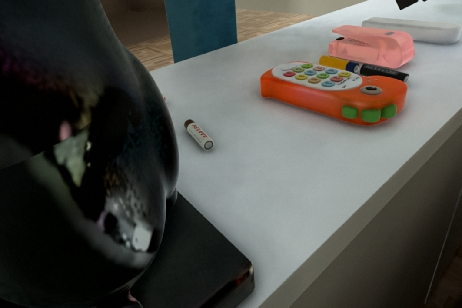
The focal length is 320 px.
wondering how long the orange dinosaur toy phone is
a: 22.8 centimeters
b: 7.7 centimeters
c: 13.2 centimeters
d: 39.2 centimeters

c

